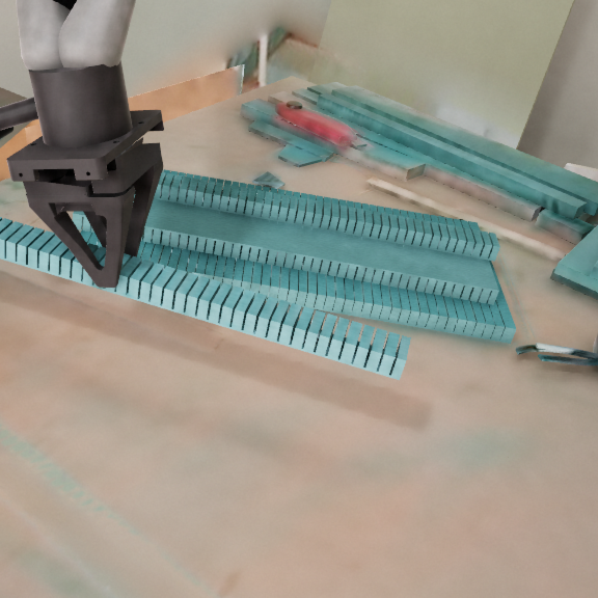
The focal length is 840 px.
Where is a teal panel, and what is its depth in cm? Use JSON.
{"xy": [423, 272], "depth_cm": 77.5}
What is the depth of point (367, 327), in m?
0.553
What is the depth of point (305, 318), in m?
0.552
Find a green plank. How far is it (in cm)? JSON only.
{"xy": [506, 180], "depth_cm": 100.7}
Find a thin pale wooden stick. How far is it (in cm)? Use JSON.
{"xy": [550, 252], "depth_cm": 91.2}
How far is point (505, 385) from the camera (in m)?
0.700
